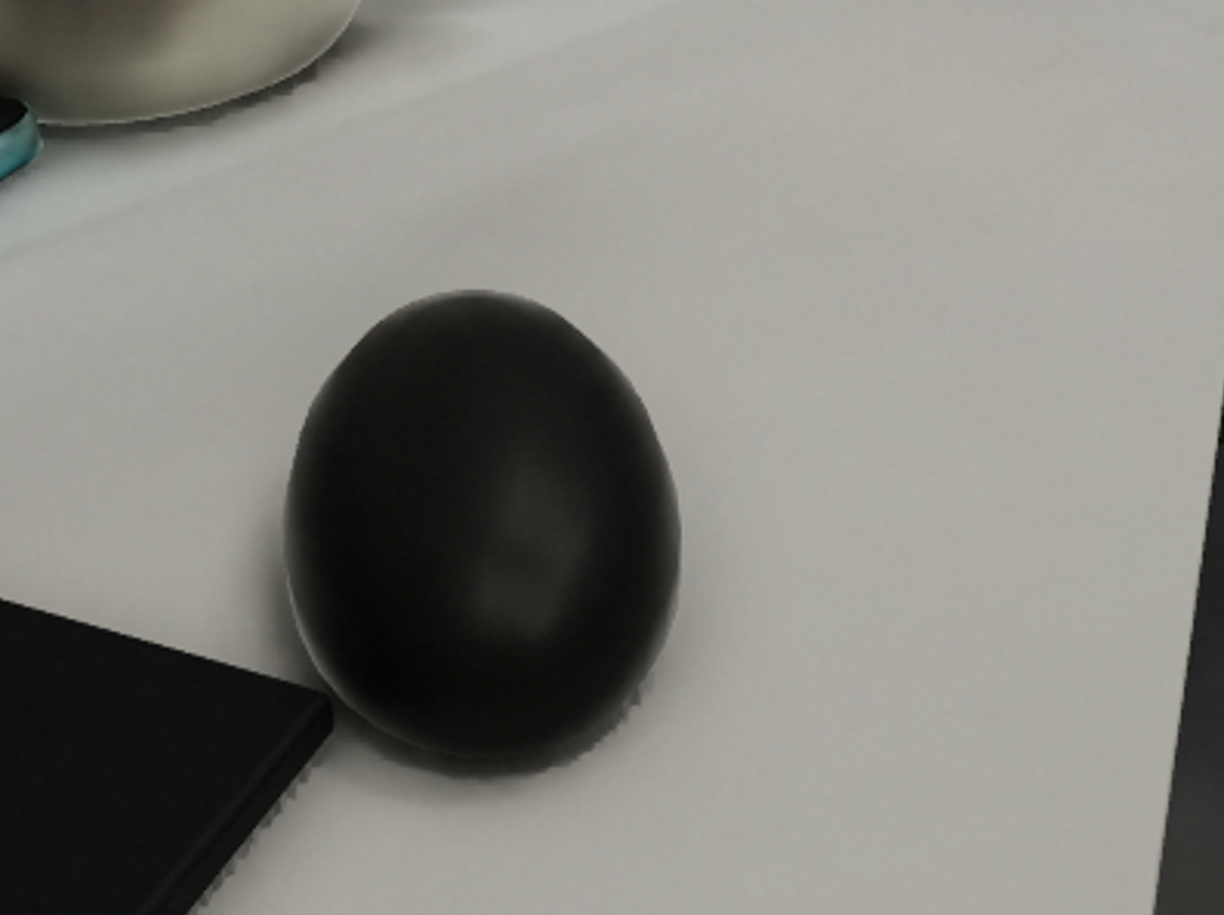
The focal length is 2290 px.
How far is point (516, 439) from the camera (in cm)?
33.7
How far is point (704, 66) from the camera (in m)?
0.526
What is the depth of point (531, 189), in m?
0.477
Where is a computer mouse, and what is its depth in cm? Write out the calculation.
Position in the image: (430, 439)
Edges: (280, 523), (680, 523)
Apparent size = 680 − 280 = 400 px
Physical size ≈ 6.1 cm
Distance from the camera = focal length × physical size ÷ apparent size = 2290 × 6.1 ÷ 400 = 34.9 cm
